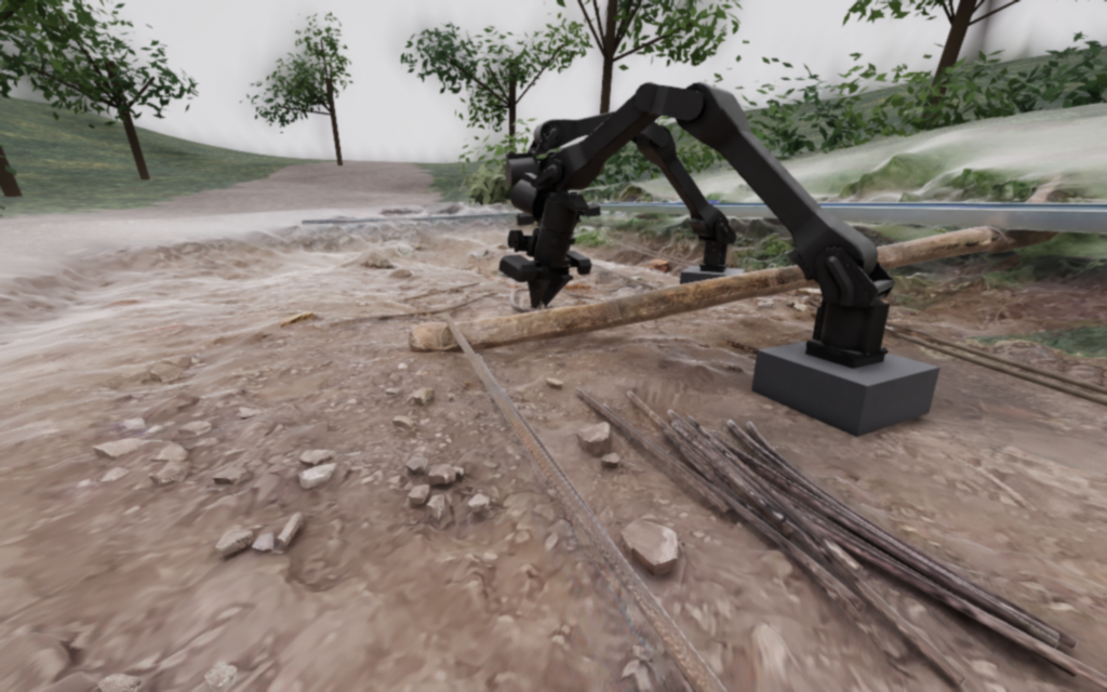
Question: Tell me how wide the pinkish-brown stone @ [640, 537] is. Report lengths in millimetres.
Answer: Approx. 33 millimetres

Question: Determine whether the pinkish-brown stone @ [640, 537] or the wooden pole @ [555, 328] is closer to the camera.
Answer: The pinkish-brown stone

Question: What's the range from the camera to the long brown rod @ [641, 594], in millimetres?
Answer: Approx. 259 millimetres

Question: how far away is the long blue-grey metal strip @ [1081, 216] from the camera in this shot
Report lengths in millimetres.
Answer: Approx. 925 millimetres

